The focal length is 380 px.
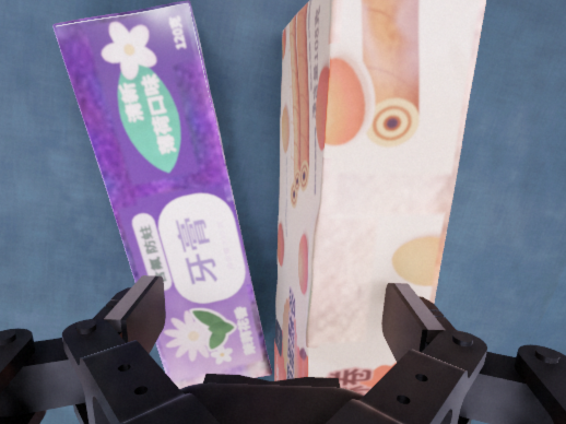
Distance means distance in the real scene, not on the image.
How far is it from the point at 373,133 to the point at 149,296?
0.096 metres

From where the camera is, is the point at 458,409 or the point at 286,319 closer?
the point at 458,409

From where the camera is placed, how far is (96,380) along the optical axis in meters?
0.072

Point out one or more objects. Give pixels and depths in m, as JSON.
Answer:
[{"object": "purple toothpaste box", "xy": [140, 108], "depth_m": 0.168}]

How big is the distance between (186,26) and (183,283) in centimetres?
11.5

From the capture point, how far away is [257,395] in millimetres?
78

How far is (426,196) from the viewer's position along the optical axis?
0.482 feet

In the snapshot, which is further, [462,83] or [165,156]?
[165,156]

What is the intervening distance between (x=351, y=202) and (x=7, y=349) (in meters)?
0.113

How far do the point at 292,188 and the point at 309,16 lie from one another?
0.072m

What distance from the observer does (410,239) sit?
0.150 m

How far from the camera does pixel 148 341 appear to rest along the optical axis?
4.97 inches

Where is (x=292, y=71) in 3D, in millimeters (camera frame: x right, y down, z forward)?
(4, -65, 186)

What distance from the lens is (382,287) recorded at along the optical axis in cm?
15.3

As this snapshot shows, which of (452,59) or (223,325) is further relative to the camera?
(223,325)

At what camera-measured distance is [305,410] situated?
2.94 inches

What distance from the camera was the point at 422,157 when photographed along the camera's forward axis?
0.469ft

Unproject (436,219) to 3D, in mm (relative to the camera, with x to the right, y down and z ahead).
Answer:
(59, 3, 149)
